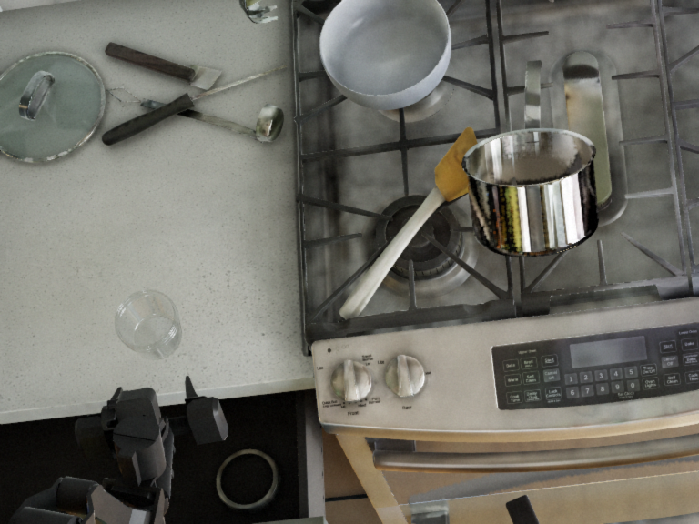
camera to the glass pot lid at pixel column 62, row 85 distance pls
Roughly 3.17 m from the viewpoint.

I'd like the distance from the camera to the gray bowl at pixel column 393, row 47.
Roughly 3.07 m.

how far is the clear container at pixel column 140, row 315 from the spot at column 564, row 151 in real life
roughly 0.60 m

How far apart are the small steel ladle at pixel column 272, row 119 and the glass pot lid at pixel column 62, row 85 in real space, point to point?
Approximately 0.32 m.

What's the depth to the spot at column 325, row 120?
It's roughly 3.10 m from the lens.

